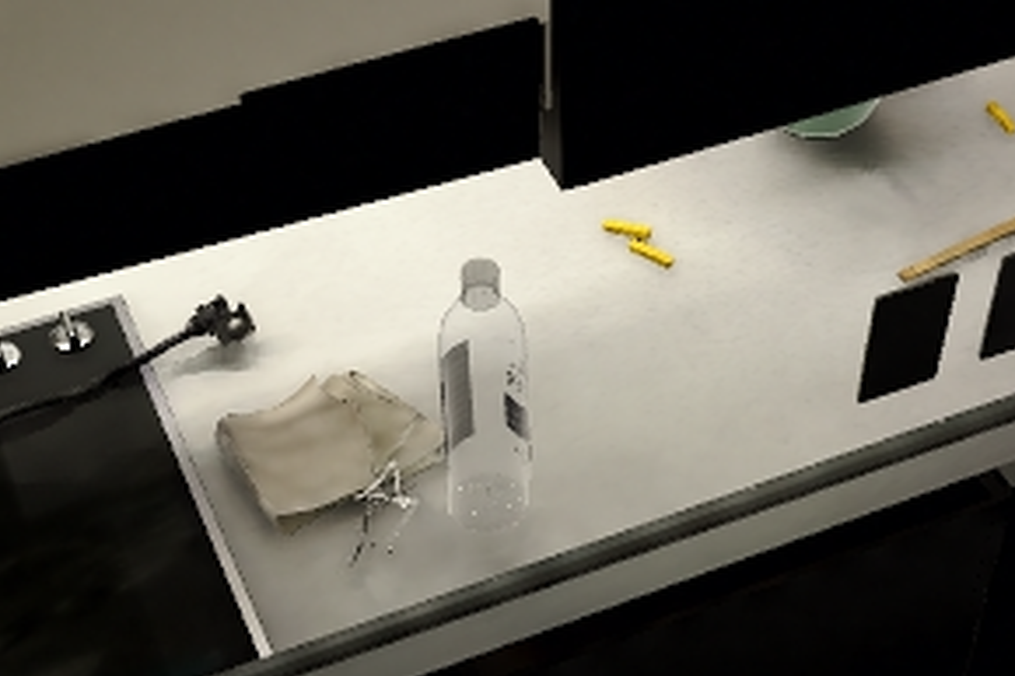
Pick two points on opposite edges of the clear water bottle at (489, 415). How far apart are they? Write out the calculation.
True size ≈ 6.9 cm
Edge pixels: (444, 415), (527, 415)
Size in pixels = 527 - 444 = 83 px
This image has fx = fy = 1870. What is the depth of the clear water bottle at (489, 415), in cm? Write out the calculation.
Depth = focal length · true size / size in pixels = 1870 · 6.9 / 83 = 155.5 cm
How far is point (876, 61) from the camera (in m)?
1.24
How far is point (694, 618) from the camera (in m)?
1.64
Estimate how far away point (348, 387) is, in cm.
175.5
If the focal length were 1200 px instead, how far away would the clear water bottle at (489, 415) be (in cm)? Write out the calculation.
Depth = focal length · true size / size in pixels = 1200 · 6.9 / 83 = 99.8 cm
